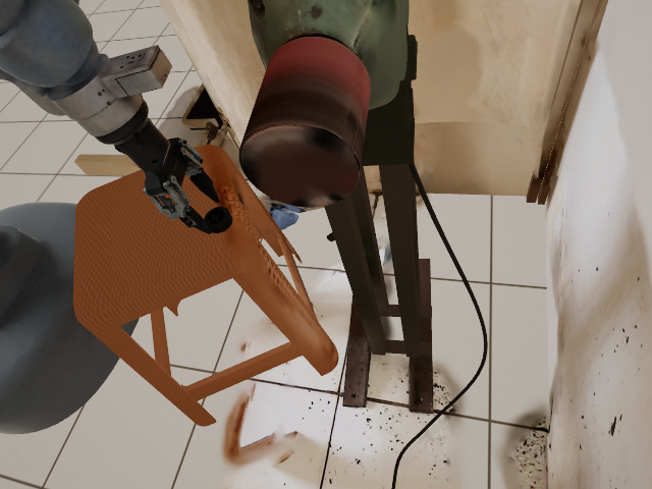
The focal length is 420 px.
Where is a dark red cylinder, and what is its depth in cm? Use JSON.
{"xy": [289, 127], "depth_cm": 24.2}
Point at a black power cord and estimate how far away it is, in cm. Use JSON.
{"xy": [418, 179], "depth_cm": 47.8}
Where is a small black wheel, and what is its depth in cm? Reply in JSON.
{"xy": [213, 220], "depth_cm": 63.3}
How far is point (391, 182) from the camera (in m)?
0.474
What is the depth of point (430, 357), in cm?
92.9
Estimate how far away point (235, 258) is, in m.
0.619
